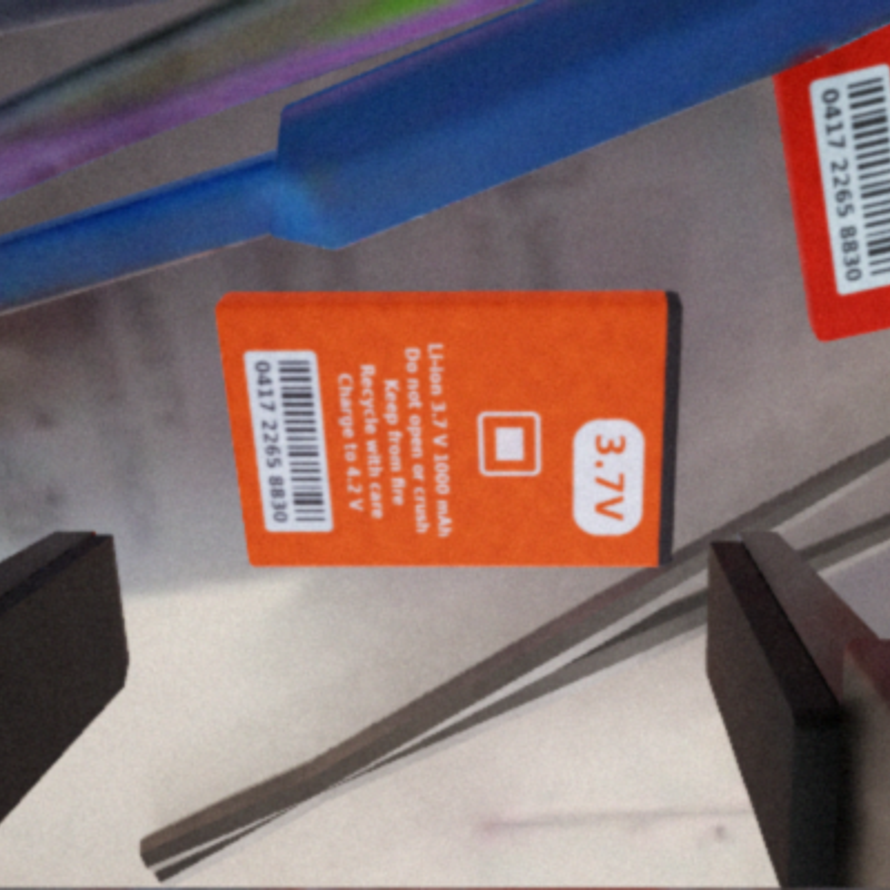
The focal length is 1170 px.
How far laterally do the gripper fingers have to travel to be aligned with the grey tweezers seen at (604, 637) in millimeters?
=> 20 millimetres to the right
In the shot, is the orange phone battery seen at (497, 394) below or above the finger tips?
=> above
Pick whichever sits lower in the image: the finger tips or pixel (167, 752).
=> pixel (167, 752)
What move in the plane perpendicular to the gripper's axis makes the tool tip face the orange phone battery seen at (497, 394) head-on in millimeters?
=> 8 millimetres to the right / 19 millimetres up
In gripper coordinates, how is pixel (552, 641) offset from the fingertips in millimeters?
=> 14 millimetres to the right / 14 millimetres down / 26 millimetres forward
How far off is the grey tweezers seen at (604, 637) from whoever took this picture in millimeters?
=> roughly 147 millimetres
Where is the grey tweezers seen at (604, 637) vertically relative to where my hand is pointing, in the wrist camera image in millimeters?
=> 13 millimetres down
